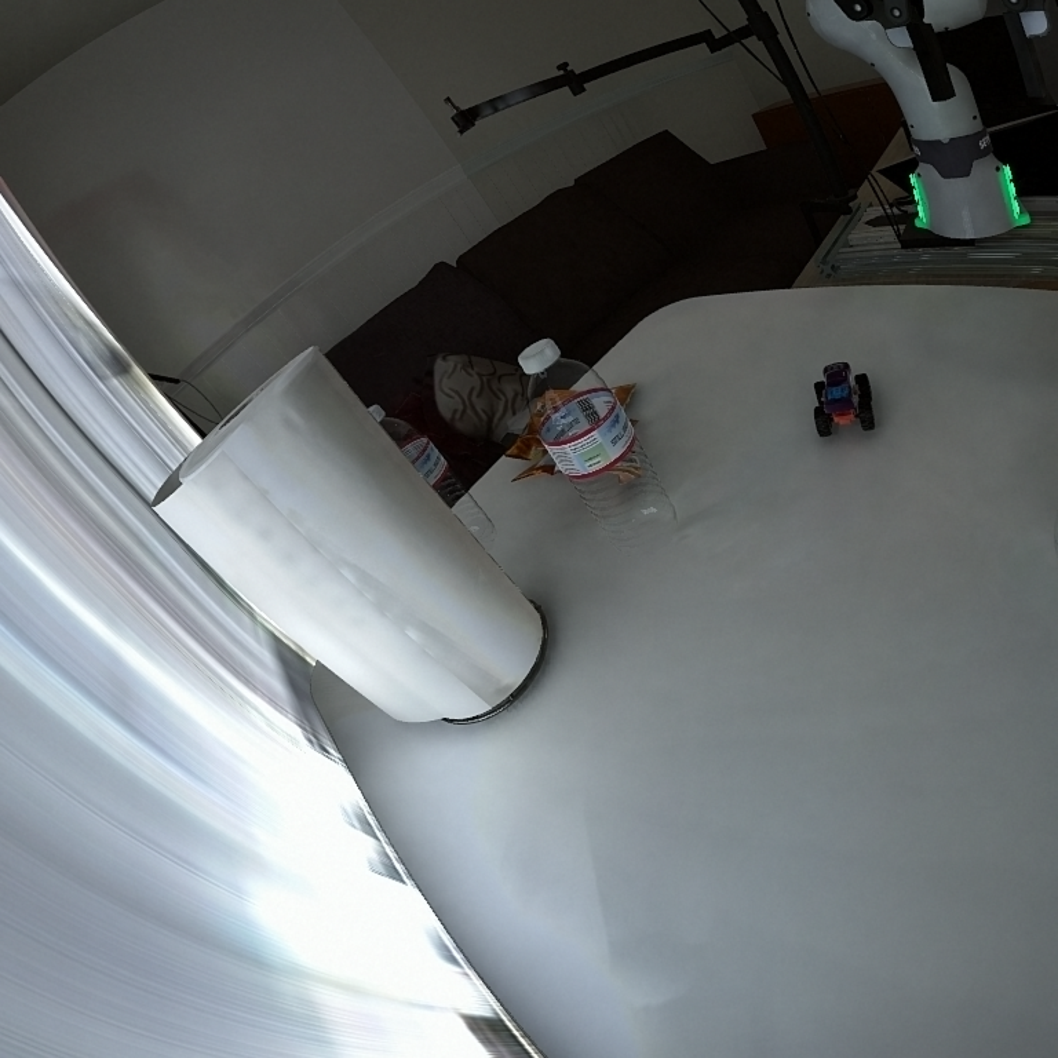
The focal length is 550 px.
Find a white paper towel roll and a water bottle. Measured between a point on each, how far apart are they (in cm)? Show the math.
White paper towel roll: pixel (397, 633), depth ≈ 34.6 cm
Water bottle: pixel (595, 441), depth ≈ 37.5 cm
Offset in the image plane ≈ 18.5 cm
Depth offset = 37.5 − 34.6 = 2.9 cm
Straight-line distance = √(offset in the image plane² + depth offset²) = √(18.5² + 2.9²) = 18.7 cm
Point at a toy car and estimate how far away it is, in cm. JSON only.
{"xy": [834, 396], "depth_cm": 39.0}
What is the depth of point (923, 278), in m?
0.57
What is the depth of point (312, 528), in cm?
29.8
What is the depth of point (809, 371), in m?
0.50
